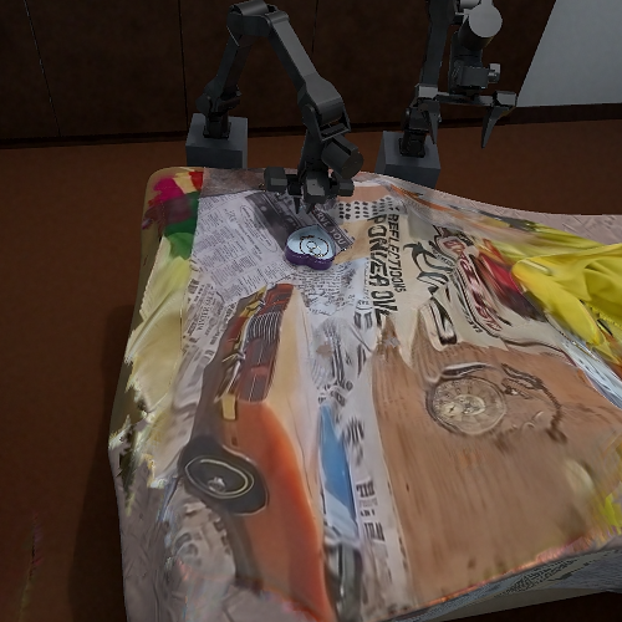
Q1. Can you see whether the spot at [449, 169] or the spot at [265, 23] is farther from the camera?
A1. spot at [449, 169]

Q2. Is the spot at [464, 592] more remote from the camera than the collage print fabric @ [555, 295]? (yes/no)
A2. no

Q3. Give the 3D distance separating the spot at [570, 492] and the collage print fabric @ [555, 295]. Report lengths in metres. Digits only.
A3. 0.55

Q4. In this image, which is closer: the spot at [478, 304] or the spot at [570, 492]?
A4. spot at [570, 492]

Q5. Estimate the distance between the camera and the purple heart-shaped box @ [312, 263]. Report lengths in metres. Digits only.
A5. 1.23

